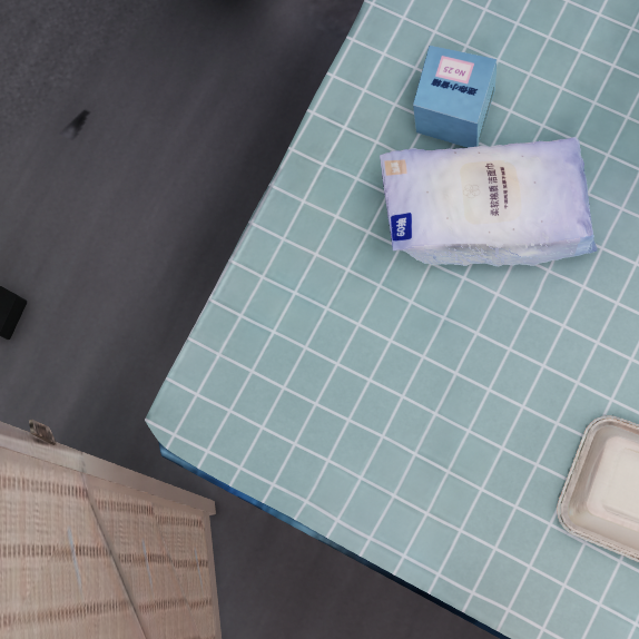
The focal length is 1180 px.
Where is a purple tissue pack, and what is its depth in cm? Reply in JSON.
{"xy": [546, 204], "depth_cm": 117.1}
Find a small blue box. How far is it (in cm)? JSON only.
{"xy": [449, 77], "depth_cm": 123.4}
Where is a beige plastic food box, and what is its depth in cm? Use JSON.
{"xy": [625, 471], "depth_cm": 115.9}
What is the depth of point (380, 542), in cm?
122.2
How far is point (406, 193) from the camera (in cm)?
119.5
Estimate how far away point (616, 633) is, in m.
1.180
